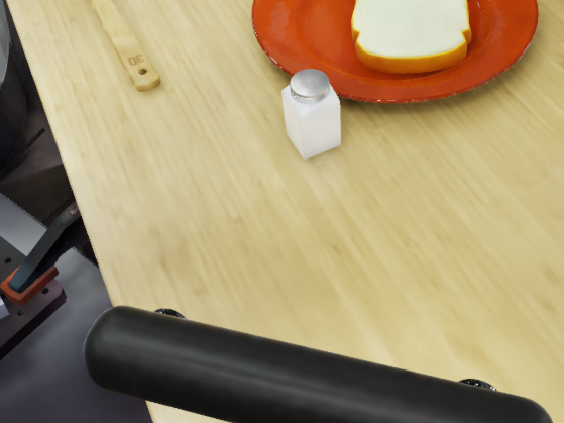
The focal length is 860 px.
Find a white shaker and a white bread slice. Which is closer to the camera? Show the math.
White shaker: pixel (315, 131), depth ≈ 66.6 cm
White bread slice: pixel (431, 13), depth ≈ 76.6 cm
Compare the depths: 66.6 < 76.6
Closer: white shaker
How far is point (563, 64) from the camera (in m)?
0.740
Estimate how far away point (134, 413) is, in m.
0.637
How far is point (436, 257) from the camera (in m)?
0.606
